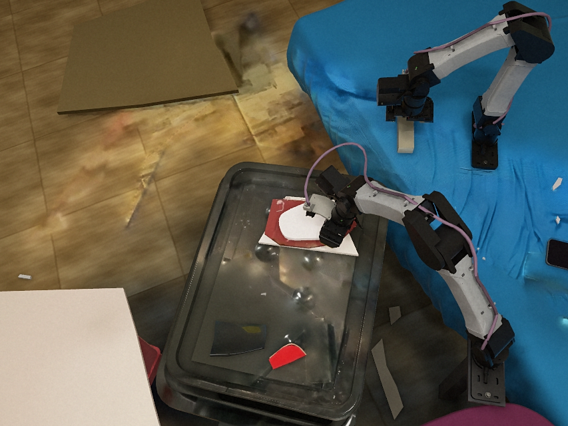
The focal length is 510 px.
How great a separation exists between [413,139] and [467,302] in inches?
23.57

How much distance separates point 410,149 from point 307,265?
0.449 metres

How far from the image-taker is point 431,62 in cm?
118.7

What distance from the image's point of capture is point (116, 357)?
1294mm

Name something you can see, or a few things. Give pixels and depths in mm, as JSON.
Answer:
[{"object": "beige rectangular block", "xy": [407, 145], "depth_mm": 1467}]

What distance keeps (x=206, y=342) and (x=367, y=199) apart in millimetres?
570

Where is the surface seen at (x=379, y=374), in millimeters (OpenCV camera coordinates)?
(311, 525, 1660)

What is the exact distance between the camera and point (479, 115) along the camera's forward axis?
133.7 cm

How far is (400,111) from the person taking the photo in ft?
4.529

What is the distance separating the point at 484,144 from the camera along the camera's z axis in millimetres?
1430

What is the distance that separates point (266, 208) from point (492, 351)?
28.06 inches

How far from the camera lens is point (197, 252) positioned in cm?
145.6

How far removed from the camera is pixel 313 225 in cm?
140.9

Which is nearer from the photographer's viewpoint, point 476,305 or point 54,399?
point 476,305

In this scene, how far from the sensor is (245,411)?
4.067ft

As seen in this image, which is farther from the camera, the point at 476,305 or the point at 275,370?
the point at 275,370

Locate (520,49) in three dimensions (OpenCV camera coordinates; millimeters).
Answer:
(512, -354, 1108)

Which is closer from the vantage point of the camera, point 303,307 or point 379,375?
point 303,307
